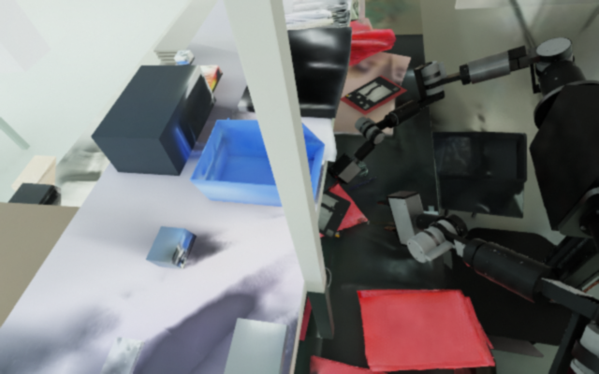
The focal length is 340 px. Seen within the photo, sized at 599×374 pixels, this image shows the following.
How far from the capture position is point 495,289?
5.034 ft

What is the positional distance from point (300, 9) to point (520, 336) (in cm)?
157.8

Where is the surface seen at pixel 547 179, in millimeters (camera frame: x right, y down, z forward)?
(733, -23, 1016)

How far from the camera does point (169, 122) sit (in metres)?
0.917

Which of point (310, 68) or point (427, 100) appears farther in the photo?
point (427, 100)

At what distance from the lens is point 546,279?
0.516 metres

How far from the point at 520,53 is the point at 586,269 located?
815 mm

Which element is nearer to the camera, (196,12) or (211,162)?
(211,162)

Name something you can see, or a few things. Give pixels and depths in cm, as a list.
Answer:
- pinkish beige slab [388,67]: 192.4 cm
- dark box [154,133]: 88.8 cm

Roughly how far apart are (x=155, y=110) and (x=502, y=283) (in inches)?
35.38

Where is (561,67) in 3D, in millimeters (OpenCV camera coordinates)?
(843, -385, 1109)

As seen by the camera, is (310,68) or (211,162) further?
(310,68)

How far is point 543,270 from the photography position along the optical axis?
0.517 metres

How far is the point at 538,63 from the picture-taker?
3.924 ft

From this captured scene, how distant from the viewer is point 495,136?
1.715 m

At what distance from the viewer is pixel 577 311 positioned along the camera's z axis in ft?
1.526

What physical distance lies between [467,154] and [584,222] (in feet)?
2.834

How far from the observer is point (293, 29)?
1368 millimetres
